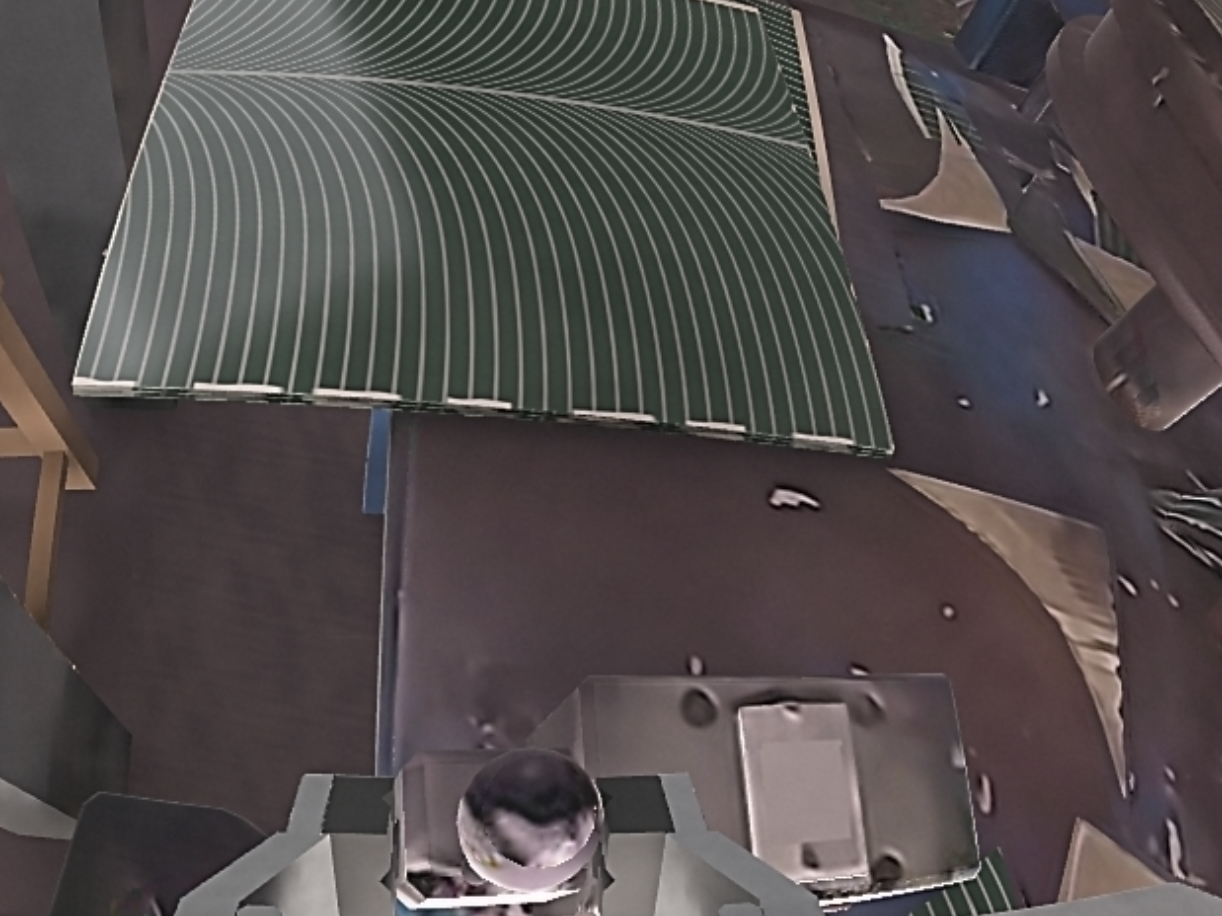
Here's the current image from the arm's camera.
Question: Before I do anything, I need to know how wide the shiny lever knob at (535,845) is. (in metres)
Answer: It's about 0.020 m across.

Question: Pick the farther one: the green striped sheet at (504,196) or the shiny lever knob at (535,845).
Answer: The green striped sheet, it's more distant.

